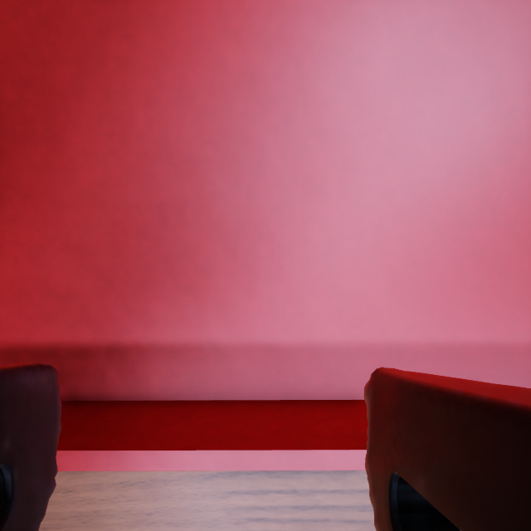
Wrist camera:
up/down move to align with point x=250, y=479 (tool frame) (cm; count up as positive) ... -11
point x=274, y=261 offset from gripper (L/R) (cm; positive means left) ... -1
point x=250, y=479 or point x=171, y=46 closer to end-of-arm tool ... point x=171, y=46
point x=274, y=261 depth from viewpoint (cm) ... 22
